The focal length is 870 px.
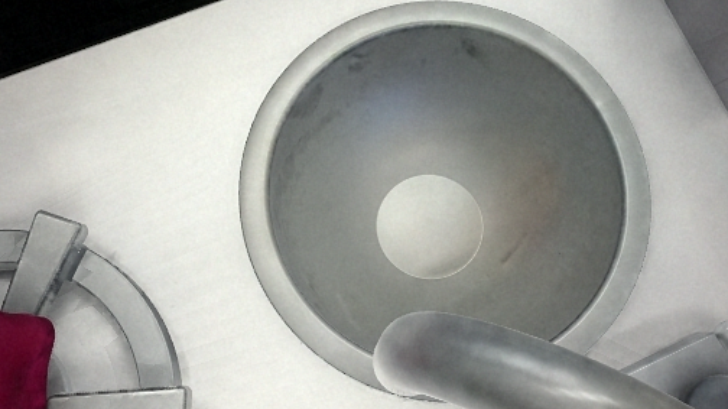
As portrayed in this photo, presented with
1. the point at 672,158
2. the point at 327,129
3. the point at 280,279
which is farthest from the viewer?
the point at 327,129

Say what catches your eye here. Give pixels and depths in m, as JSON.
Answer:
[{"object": "gray sink bowl", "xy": [436, 171], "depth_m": 0.414}, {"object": "tap spout", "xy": [603, 398], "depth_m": 0.166}]

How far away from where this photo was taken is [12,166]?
0.34 m

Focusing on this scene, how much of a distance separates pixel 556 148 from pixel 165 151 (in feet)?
0.56

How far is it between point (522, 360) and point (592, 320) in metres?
0.17

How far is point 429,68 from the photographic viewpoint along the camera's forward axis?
0.39 meters

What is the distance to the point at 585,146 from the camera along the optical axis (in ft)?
1.22

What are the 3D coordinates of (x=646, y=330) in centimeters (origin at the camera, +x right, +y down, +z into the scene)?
(11.0, 4.9, 33.7)

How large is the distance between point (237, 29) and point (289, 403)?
0.504 feet

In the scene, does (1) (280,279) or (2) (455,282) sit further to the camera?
(2) (455,282)

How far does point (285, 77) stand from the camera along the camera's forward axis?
0.35 meters

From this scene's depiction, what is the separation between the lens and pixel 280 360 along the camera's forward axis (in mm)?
329

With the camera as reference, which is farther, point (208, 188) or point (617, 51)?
point (617, 51)

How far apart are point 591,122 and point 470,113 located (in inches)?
2.42

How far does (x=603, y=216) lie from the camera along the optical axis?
36.4cm

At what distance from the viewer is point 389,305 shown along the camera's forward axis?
38.7 centimetres

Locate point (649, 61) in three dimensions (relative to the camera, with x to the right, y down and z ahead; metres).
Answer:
(0.122, -0.061, 0.367)

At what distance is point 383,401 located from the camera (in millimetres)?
326
